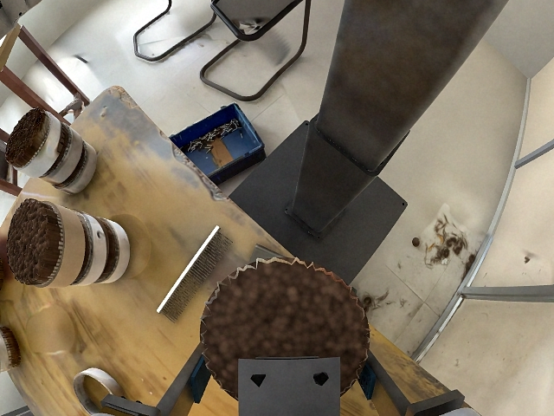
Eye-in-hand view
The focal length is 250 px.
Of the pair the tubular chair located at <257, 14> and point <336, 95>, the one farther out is the tubular chair located at <257, 14>.
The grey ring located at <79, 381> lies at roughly twenty-six centimetres from the camera.
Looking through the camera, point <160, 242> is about thirty-three centimetres away.
